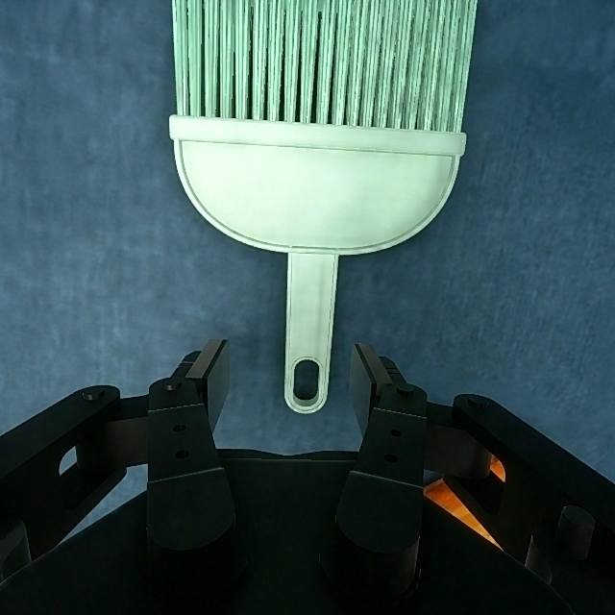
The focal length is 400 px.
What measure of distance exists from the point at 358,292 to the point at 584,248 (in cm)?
10.6

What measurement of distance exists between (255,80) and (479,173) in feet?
0.334

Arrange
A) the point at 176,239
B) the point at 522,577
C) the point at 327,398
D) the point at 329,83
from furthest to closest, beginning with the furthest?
the point at 327,398, the point at 176,239, the point at 329,83, the point at 522,577

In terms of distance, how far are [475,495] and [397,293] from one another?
0.335 feet

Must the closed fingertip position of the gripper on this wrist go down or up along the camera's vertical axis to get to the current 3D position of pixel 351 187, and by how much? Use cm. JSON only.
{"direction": "up", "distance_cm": 7.3}

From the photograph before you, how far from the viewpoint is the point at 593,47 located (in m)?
0.166

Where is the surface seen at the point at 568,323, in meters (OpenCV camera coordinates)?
(0.127, 0.008, 0.195)

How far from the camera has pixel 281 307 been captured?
0.188m

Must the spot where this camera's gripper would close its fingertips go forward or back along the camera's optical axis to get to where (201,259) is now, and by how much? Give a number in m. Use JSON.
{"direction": "forward", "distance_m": 0.028}

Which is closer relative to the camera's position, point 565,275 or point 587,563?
point 587,563

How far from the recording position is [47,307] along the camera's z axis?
0.603ft

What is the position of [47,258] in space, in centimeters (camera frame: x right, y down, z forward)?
(-11.5, -2.2, 17.8)

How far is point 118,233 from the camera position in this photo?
0.177m

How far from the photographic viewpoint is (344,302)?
189 millimetres

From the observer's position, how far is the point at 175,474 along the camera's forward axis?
0.068m

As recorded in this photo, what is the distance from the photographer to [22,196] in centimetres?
17.2

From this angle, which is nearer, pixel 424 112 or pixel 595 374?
pixel 424 112

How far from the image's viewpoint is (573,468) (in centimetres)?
8.3

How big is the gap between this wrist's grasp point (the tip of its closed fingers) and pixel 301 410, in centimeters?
4.8

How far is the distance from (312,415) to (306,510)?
0.134m

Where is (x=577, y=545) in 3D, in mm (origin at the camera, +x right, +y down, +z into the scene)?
(46, 41, 69)

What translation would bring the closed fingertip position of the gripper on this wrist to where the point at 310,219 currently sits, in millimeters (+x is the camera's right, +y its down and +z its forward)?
(8, -61, 18)

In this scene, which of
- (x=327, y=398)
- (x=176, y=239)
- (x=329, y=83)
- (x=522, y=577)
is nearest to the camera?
(x=522, y=577)

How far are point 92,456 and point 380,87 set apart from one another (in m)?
0.159

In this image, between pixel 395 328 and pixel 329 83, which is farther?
pixel 395 328

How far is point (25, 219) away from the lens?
0.571 ft

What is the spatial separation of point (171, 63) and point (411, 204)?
0.113 meters
